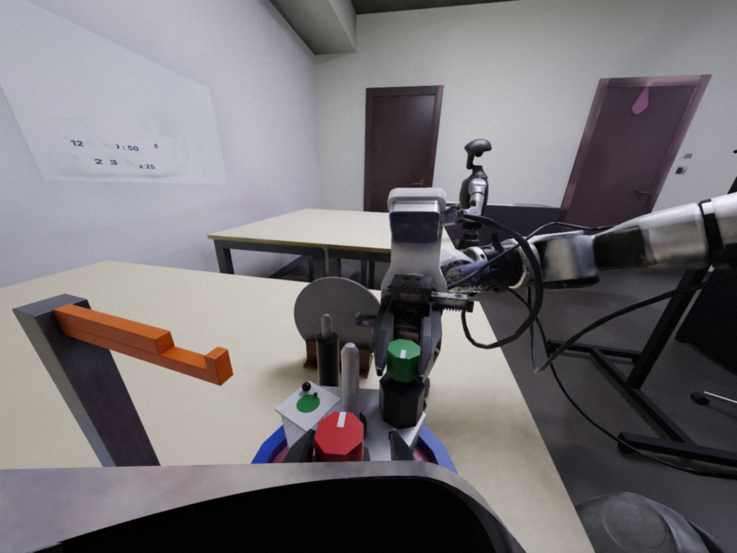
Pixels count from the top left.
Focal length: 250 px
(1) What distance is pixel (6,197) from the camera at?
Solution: approx. 87.4 cm
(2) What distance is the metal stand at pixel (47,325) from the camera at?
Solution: approx. 8.8 cm
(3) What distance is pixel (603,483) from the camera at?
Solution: approx. 94.1 cm
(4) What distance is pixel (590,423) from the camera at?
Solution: approx. 117.2 cm
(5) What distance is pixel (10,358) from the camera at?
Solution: approx. 39.8 cm
